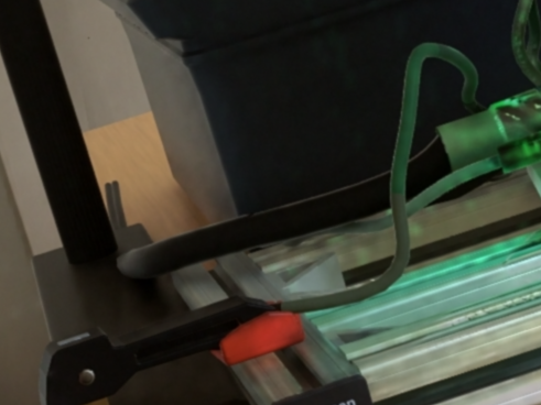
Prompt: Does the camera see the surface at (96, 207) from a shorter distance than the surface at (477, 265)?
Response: No.

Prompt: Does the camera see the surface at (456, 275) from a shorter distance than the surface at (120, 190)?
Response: Yes.

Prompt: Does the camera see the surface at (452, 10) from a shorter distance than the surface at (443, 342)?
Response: No.

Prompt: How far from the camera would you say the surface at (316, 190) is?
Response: 96.7 cm.

